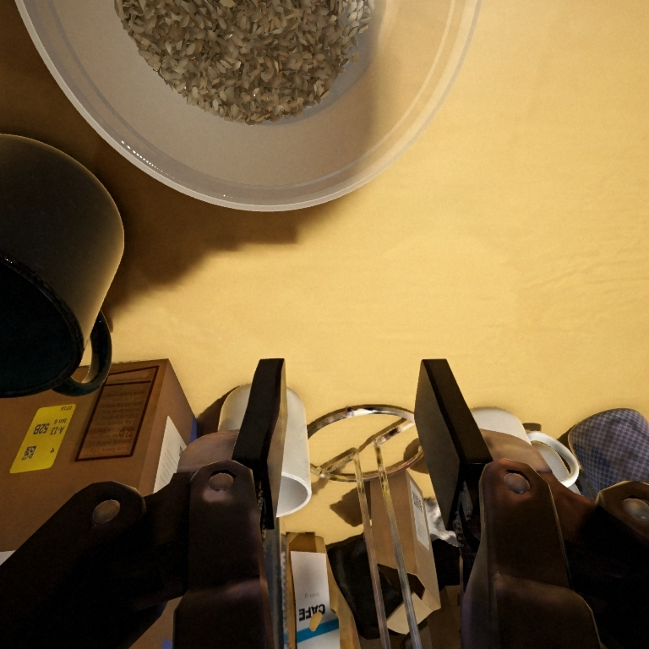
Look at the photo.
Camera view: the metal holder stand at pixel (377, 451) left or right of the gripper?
right

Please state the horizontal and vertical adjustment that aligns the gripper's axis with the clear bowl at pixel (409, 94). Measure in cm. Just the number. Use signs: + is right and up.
(2.4, 7.0)

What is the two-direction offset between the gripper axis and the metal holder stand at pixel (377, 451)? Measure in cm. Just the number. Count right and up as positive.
(4.3, -23.9)

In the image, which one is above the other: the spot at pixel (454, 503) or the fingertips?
the fingertips

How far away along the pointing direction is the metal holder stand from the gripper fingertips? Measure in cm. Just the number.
20.8

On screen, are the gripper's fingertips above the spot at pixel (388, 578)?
yes

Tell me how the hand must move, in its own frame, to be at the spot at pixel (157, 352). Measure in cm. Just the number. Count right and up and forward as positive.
(-13.6, -10.9, 18.3)

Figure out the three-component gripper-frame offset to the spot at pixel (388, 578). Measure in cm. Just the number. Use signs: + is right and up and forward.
(5.8, -37.6, 16.5)

